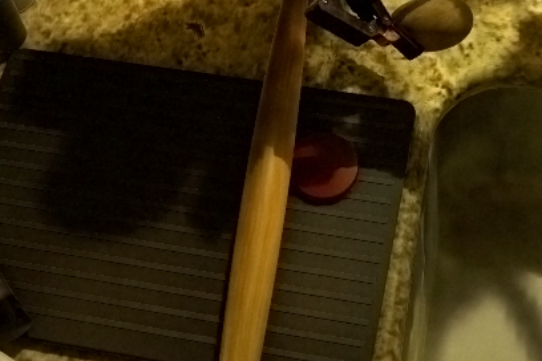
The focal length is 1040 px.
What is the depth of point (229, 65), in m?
1.058
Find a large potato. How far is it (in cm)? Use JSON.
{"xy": [424, 15], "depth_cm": 90.3}
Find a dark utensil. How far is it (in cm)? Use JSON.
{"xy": [9, 323], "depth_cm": 89.8}
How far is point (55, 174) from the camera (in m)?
0.999
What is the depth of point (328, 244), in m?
0.950
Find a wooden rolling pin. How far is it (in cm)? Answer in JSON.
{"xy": [262, 222], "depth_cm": 91.9}
